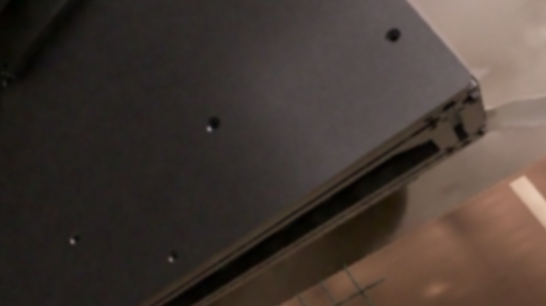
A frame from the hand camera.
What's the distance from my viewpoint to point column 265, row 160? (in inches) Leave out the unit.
17
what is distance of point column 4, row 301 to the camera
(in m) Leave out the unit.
0.51
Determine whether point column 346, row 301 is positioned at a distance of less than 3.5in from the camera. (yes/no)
no
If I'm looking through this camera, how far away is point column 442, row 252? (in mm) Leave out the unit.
196
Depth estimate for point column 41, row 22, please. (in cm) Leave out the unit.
53
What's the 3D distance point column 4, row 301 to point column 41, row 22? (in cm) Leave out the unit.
31
